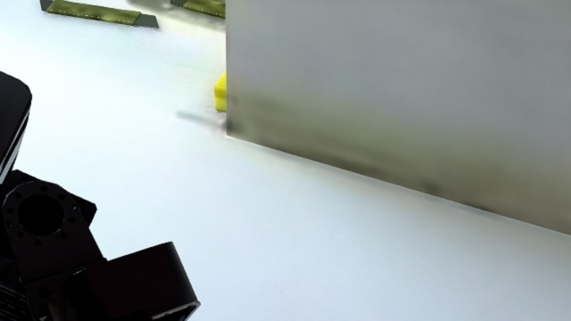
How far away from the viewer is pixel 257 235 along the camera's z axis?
105.7cm

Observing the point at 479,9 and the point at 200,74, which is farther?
the point at 200,74

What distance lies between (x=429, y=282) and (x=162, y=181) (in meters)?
0.197

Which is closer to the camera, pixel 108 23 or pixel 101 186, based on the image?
pixel 101 186

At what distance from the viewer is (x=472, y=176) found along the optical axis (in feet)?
3.527

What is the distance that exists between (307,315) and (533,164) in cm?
17.5

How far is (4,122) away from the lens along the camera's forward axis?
77.3cm

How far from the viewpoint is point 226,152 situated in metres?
1.135

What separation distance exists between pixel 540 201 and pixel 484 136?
0.176ft

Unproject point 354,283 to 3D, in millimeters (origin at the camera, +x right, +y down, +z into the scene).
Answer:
(42, 74, 1018)

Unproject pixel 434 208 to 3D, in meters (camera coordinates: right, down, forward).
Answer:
(0.095, 0.031, 1.085)

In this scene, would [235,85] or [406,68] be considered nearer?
[406,68]

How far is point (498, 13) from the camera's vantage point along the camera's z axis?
1.006 metres

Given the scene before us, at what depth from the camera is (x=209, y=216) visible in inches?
42.29

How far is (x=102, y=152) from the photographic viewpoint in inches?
44.64

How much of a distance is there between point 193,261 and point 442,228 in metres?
0.160

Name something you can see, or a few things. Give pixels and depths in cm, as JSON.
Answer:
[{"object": "olive green cutter blade", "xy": [53, 8], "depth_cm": 129.1}]

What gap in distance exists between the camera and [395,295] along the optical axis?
3.310 ft
